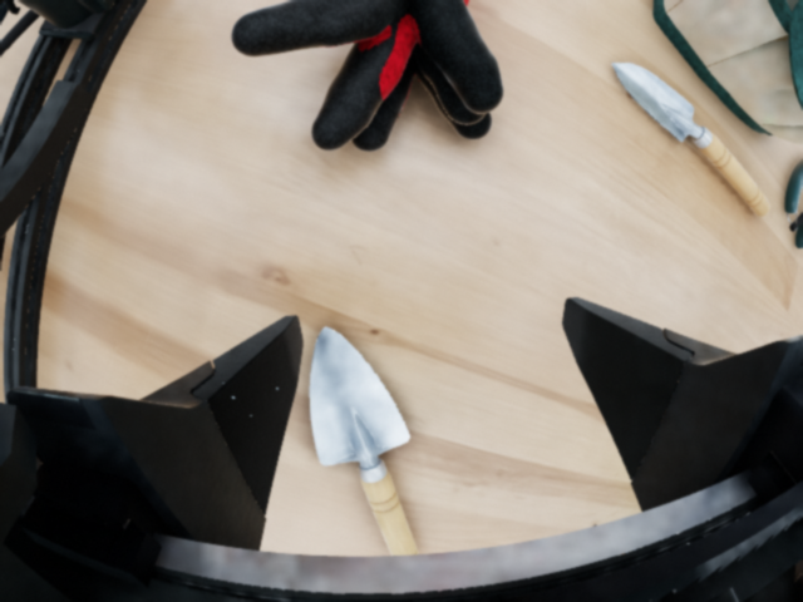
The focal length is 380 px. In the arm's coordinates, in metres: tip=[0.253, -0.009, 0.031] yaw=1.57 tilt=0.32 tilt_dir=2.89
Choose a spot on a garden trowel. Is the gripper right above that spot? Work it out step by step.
Garden trowel: at (343, 405)
Spot straight below the gripper: (407, 292)
Offset right in the image ≈ -0.037 m
Offset up in the image ≈ -0.057 m
Image right, in the arm's axes = (cos(yaw), sin(yaw)) = (cos(1.57), sin(1.57)) = (0.001, 1.000)
Image up, in the arm's axes = (-sin(yaw), cos(yaw)) = (-1.000, 0.001)
Move = offset right × image right + offset up × image up = -0.037 × (0.001, 1.000) + (-0.057) × (-1.000, 0.001) = (0.057, -0.037) m
Target = tip + move = (0.253, -0.009) + (0.057, -0.037) = (0.310, -0.046) m
Distance to move = √(0.057² + (-0.037)²) = 0.068 m
Lined up (within 0.02 m)? 0.068 ≥ 0.02, so no
